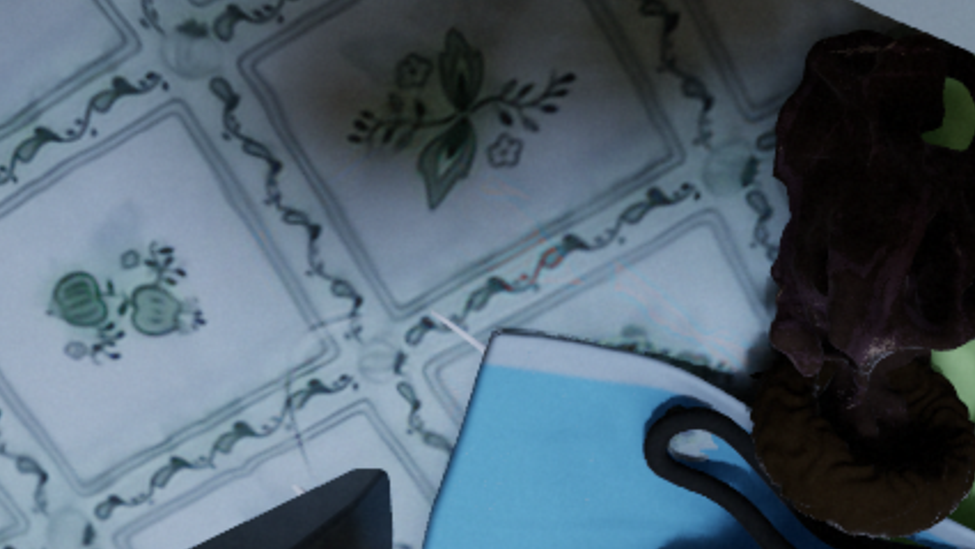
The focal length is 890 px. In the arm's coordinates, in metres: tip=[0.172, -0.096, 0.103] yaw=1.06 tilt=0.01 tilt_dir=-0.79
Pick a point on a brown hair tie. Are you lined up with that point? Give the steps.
Brown hair tie: at (946, 478)
Spot straight below the gripper: (645, 274)
Gap right in the picture ≈ 0.066 m
Gap up in the picture ≈ -0.039 m
Picture right, in the arm's axes = (cos(yaw), sin(yaw)) = (cos(1.06), sin(1.06)) = (0.489, 0.872)
Picture up, in the arm's axes = (-sin(yaw), cos(yaw)) = (-0.872, 0.489)
Move = gap right × picture right + gap up × picture up = 0.066 × (0.489, 0.872) + (-0.039) × (-0.872, 0.489) = (0.066, 0.038) m
Goal = tip + move = (0.172, -0.096) + (0.066, 0.038) = (0.238, -0.058) m
Distance to move = √(0.066² + 0.038²) = 0.076 m
Lined up (within 0.02 m)? 0.076 ≥ 0.02, so no
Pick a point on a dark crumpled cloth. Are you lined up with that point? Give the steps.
Dark crumpled cloth: at (866, 207)
Spot straight below the gripper: (645, 274)
Gap right in the picture ≈ 0.043 m
Gap up in the picture ≈ 0.023 m
Picture right, in the arm's axes = (cos(yaw), sin(yaw)) = (cos(1.06), sin(1.06)) = (0.489, 0.872)
Picture up, in the arm's axes = (-sin(yaw), cos(yaw)) = (-0.872, 0.489)
Move = gap right × picture right + gap up × picture up = 0.043 × (0.489, 0.872) + 0.023 × (-0.872, 0.489) = (0.001, 0.049) m
Goal = tip + move = (0.172, -0.096) + (0.001, 0.049) = (0.173, -0.047) m
Distance to move = √(0.001² + 0.049²) = 0.049 m
Lined up (within 0.02 m)? 0.049 ≥ 0.02, so no
